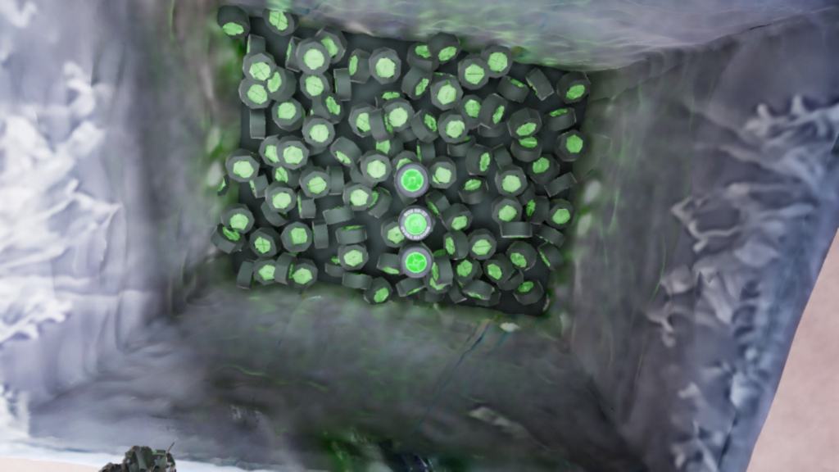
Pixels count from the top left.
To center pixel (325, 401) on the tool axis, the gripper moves 9.3 cm to the left and 19.9 cm down.
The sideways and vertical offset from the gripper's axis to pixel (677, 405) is 25.8 cm to the right and 18.3 cm down.
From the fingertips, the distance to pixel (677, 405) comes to 44.2 cm.
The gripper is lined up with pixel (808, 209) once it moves 30.9 cm to the right and 1.8 cm up.
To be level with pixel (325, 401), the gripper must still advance 34.0 cm.
